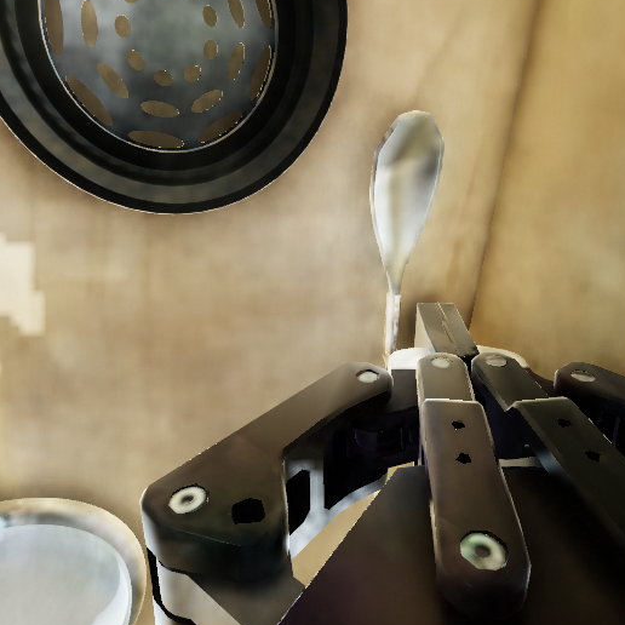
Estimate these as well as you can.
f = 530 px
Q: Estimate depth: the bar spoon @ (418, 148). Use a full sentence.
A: The distance between the lens and the bar spoon @ (418, 148) is 13.7 cm.
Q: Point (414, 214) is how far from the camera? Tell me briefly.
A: The camera is separated from point (414, 214) by 14.9 cm.
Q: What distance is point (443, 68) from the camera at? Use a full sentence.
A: The distance from the camera to point (443, 68) comes out to 13.5 cm.
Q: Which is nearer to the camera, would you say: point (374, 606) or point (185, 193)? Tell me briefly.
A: Depth-wise, of point (374, 606) and point (185, 193), the nearer is point (374, 606).
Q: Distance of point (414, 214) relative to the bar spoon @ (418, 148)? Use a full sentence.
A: The estimated distance from point (414, 214) to the bar spoon @ (418, 148) is 2.0 cm.
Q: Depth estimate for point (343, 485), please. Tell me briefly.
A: Along the camera's viewing axis, point (343, 485) is 12.4 cm out.
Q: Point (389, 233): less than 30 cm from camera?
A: Yes
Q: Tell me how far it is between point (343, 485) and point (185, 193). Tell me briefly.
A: From point (343, 485) to point (185, 193) it is 7.2 cm.
